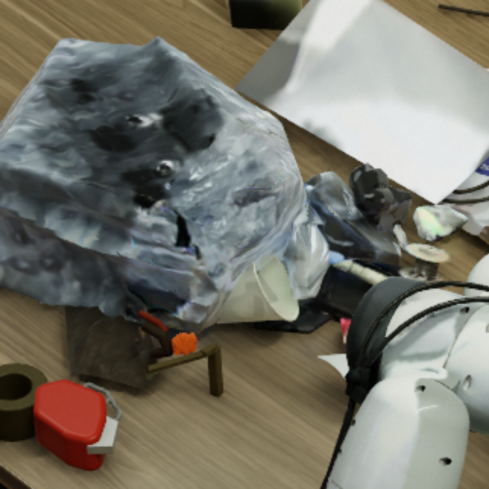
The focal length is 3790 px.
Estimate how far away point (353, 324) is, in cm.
334.6
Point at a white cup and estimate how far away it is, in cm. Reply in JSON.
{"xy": [254, 296], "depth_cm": 427.7}
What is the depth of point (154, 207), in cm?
419.9
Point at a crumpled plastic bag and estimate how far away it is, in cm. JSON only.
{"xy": [169, 189], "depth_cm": 421.0}
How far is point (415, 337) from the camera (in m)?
3.32
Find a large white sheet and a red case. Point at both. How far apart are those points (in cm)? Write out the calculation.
Large white sheet: at (357, 58), depth ≈ 456.5 cm
Red case: at (49, 410), depth ≈ 417.0 cm
Difference across the image ≈ 52.9 cm
Depth difference = 456.5 − 417.0 = 39.5 cm
Distance = √(difference across the image² + depth difference²) = √(52.9² + 39.5²) = 66.0 cm
